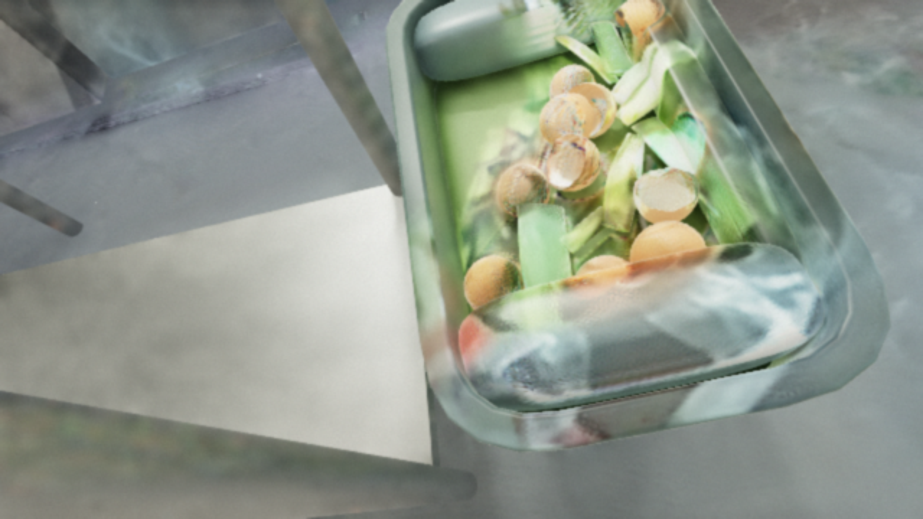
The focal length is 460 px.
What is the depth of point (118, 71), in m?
1.05
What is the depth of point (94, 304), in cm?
67.4
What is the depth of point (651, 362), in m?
0.24
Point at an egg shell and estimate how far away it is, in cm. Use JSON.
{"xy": [668, 192], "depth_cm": 32.7}
